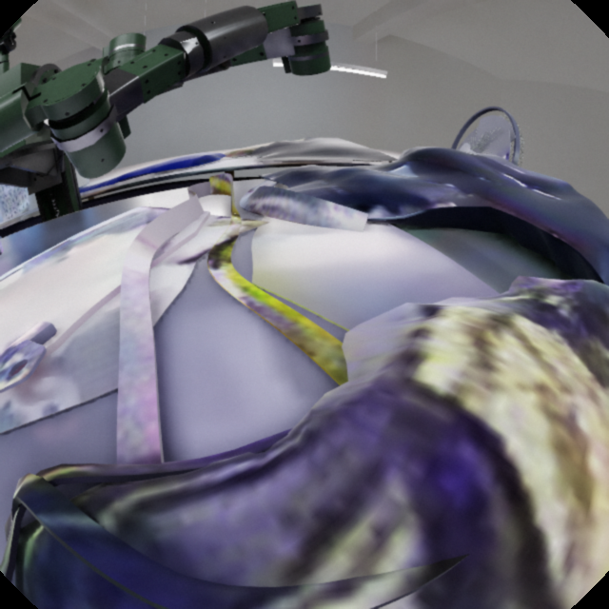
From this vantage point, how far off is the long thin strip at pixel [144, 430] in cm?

~7.3cm

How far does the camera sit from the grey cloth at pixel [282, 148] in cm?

~153.3cm

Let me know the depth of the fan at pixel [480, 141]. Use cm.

~65.4cm

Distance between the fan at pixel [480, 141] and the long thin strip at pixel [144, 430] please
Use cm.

~100.8cm

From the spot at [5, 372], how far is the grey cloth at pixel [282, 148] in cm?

~176.8cm

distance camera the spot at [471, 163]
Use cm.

~30.9cm

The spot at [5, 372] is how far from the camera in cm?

~6.8cm

